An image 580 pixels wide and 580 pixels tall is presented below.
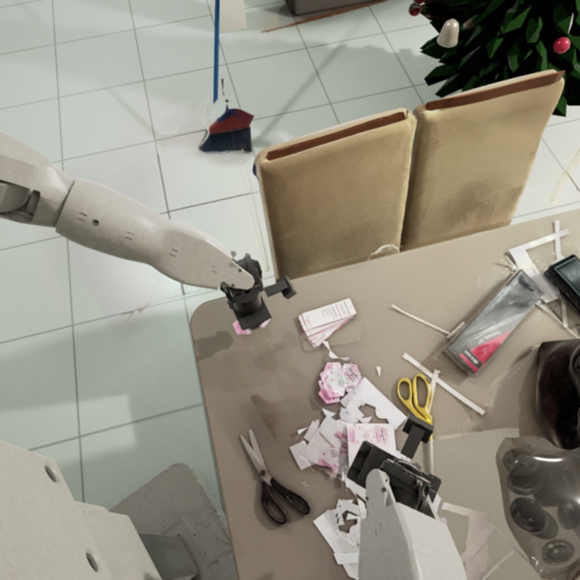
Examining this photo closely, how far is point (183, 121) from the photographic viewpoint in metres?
2.650

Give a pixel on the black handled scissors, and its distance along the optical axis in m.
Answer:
(256,452), 1.022 m

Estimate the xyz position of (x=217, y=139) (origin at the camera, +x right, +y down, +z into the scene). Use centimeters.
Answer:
(-36.4, -75.7, 246.9)

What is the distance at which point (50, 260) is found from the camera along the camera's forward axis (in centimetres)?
225.6

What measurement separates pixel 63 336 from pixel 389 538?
1857 mm

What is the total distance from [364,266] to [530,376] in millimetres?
451

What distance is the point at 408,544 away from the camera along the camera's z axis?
21.20 inches

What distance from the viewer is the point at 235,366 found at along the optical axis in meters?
1.115

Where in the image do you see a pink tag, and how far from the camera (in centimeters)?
(332, 384), 107.7 centimeters

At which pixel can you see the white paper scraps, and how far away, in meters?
[516, 253], 1.230 meters

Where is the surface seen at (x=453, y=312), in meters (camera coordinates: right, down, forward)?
(0.389, 0.054, 1.163)

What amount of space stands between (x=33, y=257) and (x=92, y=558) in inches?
78.41

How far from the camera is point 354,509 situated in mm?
968

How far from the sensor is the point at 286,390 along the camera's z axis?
108.6 centimetres

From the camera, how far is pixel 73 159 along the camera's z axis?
2543 mm

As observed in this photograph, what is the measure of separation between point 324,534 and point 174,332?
128.5 centimetres

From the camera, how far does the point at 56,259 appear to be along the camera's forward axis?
88.94 inches

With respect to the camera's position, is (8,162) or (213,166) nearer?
(8,162)

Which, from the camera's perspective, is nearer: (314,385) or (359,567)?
(359,567)

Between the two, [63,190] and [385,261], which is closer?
[63,190]
